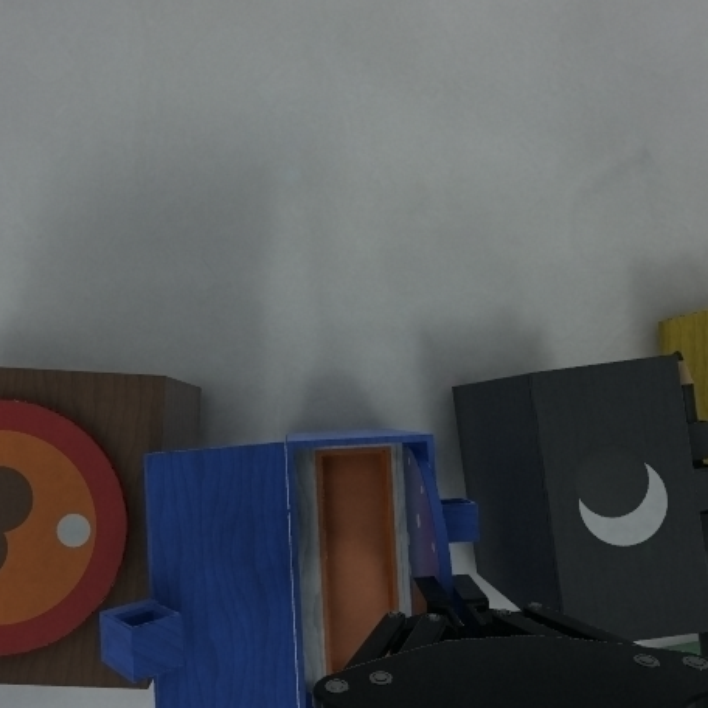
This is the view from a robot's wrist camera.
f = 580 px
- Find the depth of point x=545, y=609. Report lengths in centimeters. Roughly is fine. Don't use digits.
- Sixteen centimetres.
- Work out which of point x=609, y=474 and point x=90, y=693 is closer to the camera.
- Point x=609, y=474.
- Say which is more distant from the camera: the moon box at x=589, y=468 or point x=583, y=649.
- The moon box at x=589, y=468.
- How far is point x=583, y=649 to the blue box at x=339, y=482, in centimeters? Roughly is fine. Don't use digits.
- Eleven centimetres.
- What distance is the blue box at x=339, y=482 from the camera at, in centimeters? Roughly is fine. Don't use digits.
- Twenty-three centimetres.
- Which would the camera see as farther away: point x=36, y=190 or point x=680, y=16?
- Point x=680, y=16.
